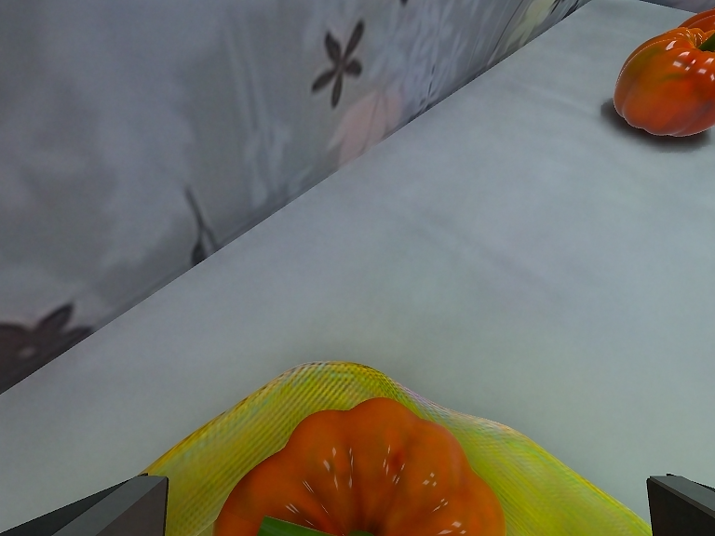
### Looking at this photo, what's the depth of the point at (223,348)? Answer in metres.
0.169 m

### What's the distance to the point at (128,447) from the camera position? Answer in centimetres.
14.3 cm

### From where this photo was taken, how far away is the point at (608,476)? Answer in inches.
5.5 in

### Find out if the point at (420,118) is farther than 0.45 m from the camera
No

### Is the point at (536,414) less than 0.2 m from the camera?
Yes

